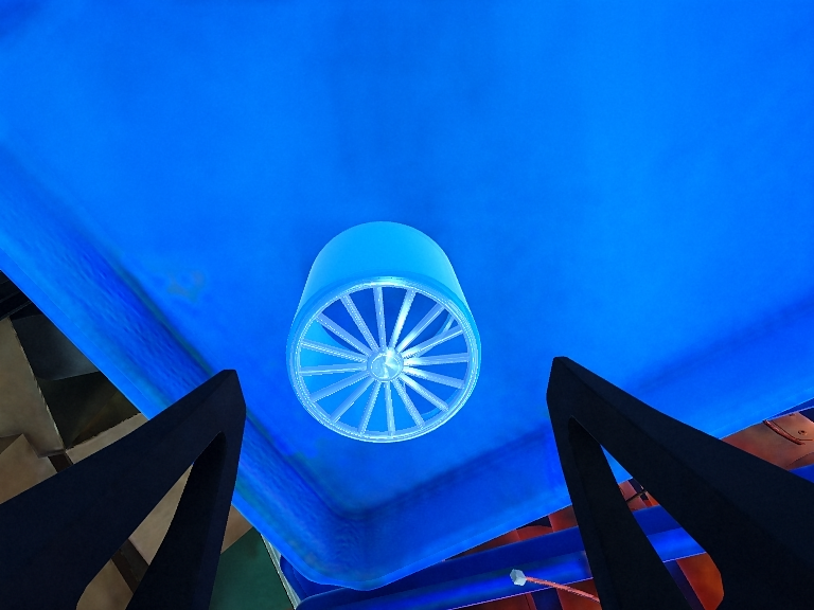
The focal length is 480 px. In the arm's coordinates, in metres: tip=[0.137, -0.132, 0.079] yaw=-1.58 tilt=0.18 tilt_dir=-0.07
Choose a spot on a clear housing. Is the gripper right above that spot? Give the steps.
Clear housing: pixel (397, 259)
Where the gripper would land: (395, 356)
Error right in the picture ≈ 0.002 m
Error up in the picture ≈ 0.023 m
Picture right, in the arm's axes = (cos(yaw), sin(yaw)) = (cos(-1.58), sin(-1.58)) = (-0.009, -1.000)
Picture up, in the arm's axes = (-sin(yaw), cos(yaw)) = (1.000, -0.009)
Move = error right · picture right + error up · picture up = 0.002 · (-0.009, -1.000) + 0.023 · (1.000, -0.009) = (0.023, -0.002) m
New position = tip + move = (0.137, -0.132) + (0.023, -0.002) = (0.160, -0.134) m
Distance to move = √(0.023² + (-0.002)²) = 0.023 m
Lined up (within 0.02 m)? 0.023 ≥ 0.02, so no
